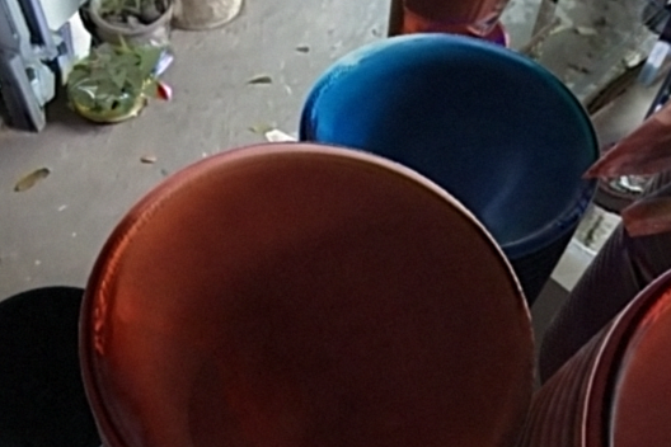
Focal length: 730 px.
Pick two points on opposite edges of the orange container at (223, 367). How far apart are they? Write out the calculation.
Actual span ~ 29.6 cm
Opposite edges: (78, 351), (535, 351)
Span in pixels = 535 - 78 = 457 px
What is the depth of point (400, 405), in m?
0.622
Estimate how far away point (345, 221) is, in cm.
60.0
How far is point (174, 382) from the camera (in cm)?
60.4
